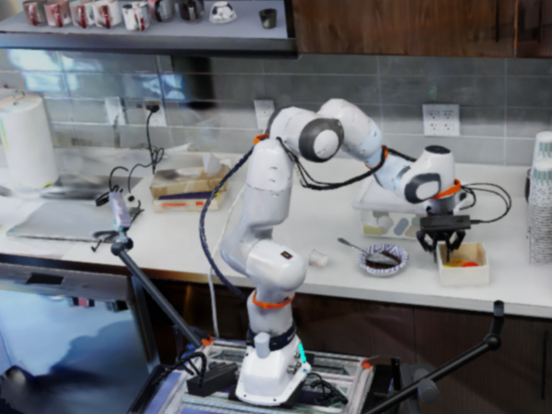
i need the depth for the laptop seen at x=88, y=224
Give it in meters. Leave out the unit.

2.93

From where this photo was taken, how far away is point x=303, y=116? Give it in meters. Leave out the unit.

1.96

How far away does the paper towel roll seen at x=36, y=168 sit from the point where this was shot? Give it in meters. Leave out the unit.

3.21

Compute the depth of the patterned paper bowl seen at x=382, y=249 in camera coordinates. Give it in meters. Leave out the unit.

2.53

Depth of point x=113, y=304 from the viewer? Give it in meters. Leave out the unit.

2.78

